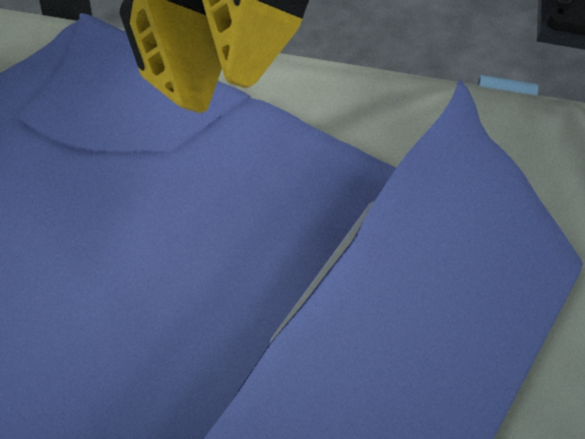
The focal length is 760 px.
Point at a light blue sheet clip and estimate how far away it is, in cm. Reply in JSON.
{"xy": [533, 90], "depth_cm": 66.6}
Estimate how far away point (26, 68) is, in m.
0.66
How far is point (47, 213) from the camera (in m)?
0.55
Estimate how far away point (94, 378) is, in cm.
46.7
